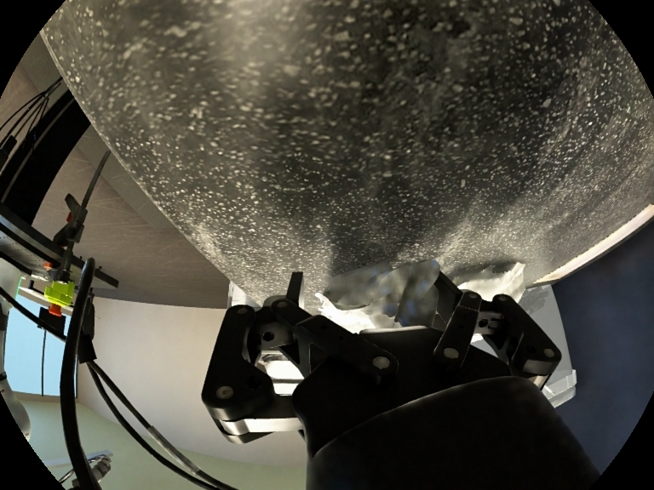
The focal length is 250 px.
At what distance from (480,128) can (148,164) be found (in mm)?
152

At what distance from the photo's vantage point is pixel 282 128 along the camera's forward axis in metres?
0.09

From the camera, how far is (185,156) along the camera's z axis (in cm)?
9.3

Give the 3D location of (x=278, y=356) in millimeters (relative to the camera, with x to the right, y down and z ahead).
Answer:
(-165, 382, 779)

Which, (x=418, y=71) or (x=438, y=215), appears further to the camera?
(x=438, y=215)

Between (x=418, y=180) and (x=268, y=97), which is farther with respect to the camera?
(x=418, y=180)

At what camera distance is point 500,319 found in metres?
0.11

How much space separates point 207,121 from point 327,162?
5.4cm

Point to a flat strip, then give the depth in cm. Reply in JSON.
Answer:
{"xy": [600, 248], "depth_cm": 21.2}

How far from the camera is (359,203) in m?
0.13

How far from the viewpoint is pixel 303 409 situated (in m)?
0.06

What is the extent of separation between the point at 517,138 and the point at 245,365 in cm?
14.7

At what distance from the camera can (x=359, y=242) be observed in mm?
175

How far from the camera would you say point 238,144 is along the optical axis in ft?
0.30

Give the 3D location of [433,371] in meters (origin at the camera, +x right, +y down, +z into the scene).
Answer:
(0.038, 0.045, 0.074)

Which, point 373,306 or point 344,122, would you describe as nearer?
point 344,122

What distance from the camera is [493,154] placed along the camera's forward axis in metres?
0.10

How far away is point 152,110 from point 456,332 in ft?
0.48
